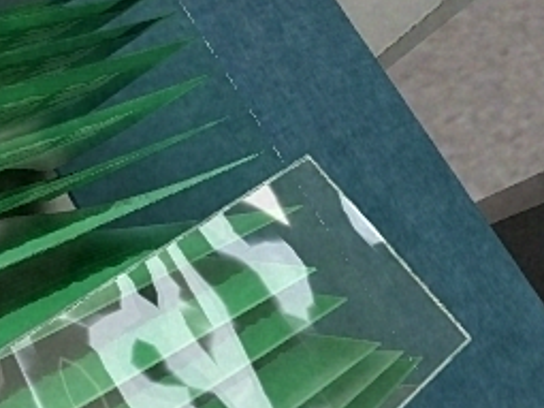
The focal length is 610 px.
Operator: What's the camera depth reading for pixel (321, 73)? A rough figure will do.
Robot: About 10 inches
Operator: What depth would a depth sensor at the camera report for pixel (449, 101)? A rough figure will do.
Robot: About 61 inches
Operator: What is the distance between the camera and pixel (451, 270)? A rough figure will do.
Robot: About 10 inches
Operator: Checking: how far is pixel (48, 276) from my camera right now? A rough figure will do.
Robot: About 4 inches
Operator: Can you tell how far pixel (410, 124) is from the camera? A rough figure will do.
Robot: About 11 inches
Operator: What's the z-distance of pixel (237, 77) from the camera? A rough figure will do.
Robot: About 9 inches
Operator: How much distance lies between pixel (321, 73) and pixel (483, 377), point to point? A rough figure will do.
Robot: About 5 inches
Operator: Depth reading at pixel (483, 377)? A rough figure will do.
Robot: About 9 inches
